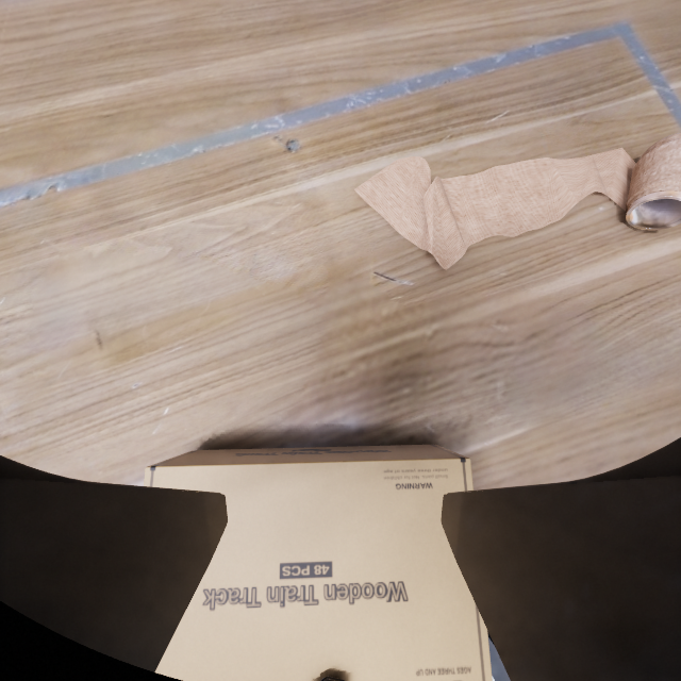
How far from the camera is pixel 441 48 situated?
340 mm

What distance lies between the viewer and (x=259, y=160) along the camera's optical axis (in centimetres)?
30.5

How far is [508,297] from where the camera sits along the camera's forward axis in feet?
0.928

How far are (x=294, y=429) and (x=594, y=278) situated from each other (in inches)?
12.34

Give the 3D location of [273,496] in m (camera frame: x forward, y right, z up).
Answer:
(0.183, -0.040, -0.094)

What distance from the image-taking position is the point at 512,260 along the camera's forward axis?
0.954 feet

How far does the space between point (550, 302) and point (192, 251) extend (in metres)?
0.338

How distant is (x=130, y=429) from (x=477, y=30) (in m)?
0.549

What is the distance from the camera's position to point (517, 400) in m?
0.264

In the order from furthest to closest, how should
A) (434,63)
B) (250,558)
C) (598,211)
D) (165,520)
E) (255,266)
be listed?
(434,63)
(598,211)
(255,266)
(250,558)
(165,520)

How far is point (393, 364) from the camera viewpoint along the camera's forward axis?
0.877 feet

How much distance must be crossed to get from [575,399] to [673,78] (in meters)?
0.393

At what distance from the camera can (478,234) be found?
29.3 cm

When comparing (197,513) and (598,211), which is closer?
(197,513)

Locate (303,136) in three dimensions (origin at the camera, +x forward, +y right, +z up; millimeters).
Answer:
(312, -38, 210)

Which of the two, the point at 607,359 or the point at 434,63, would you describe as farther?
the point at 434,63

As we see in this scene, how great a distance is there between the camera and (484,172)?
30.7 centimetres
